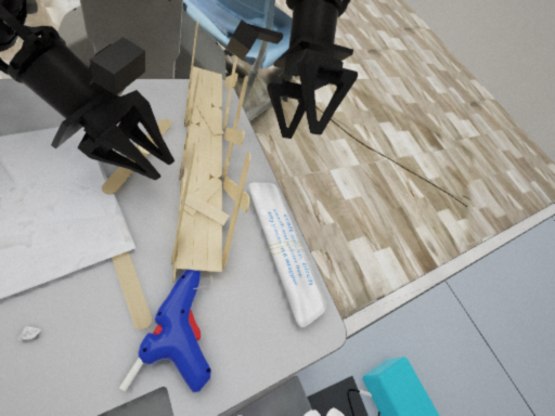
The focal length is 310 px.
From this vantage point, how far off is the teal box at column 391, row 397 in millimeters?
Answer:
~489 millimeters
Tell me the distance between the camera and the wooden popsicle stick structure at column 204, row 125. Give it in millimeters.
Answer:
~495 millimeters
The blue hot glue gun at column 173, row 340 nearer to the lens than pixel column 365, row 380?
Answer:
yes
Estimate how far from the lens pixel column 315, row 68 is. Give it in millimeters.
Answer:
~330 millimeters
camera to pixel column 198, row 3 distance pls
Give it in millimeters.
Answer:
~1170 millimeters
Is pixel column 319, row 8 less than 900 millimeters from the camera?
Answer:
yes
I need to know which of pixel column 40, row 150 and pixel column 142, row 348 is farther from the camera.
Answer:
pixel column 40, row 150
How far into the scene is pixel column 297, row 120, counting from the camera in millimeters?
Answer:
~449 millimeters
